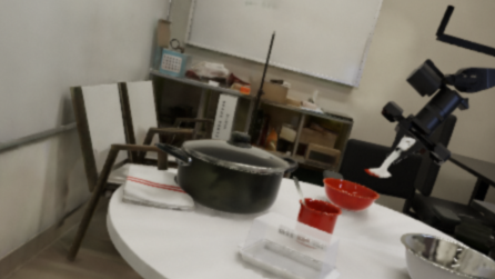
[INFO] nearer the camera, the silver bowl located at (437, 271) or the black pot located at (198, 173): the silver bowl
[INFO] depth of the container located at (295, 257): 77.9 centimeters
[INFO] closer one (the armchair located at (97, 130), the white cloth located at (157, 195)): the white cloth
